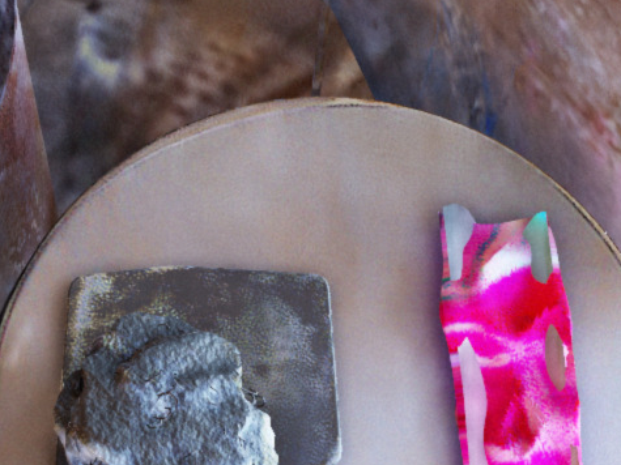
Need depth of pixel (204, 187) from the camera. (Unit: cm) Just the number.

94.1

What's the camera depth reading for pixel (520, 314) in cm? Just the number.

91.1

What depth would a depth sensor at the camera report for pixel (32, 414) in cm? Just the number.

88.6

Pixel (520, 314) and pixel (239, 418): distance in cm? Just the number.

18.2

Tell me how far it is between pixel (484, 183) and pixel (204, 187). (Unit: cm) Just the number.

16.3

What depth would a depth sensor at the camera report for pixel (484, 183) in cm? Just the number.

96.1

